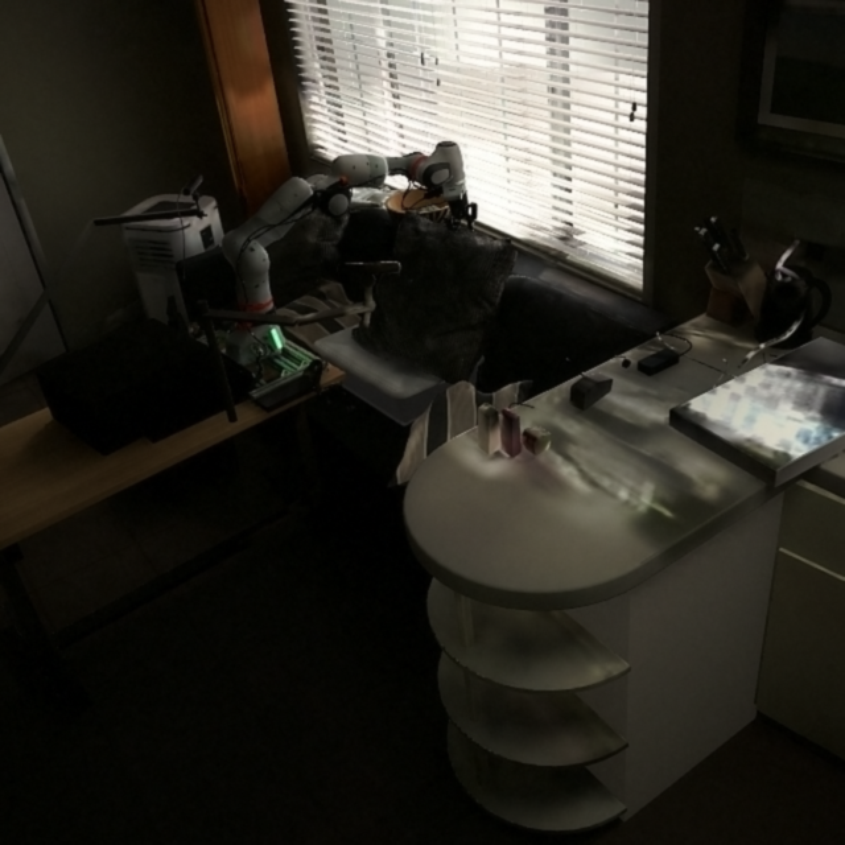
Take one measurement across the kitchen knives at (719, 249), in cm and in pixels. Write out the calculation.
Real span ≈ 16.9 cm
Edges: (704, 218), (731, 272)
Span in pixels = √((731 - 704)² + (272 - 218)²) = 60 px
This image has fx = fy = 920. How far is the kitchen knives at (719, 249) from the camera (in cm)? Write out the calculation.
Depth = focal length · real span / span in pixels = 920 · 16.9 / 60 = 259.1 cm
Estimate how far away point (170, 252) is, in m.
4.32
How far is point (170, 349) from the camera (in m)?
2.89
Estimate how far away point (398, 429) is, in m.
3.24
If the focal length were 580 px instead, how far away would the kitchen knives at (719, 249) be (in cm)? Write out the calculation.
Depth = focal length · real span / span in pixels = 580 · 16.9 / 60 = 163.4 cm
